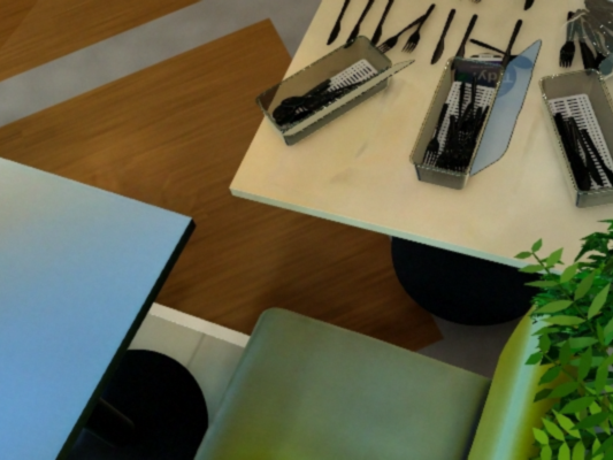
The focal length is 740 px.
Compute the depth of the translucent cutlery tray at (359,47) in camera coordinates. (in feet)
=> 4.9 ft
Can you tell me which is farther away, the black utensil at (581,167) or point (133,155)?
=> point (133,155)
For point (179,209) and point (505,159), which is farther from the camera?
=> point (179,209)
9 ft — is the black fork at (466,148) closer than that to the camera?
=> yes
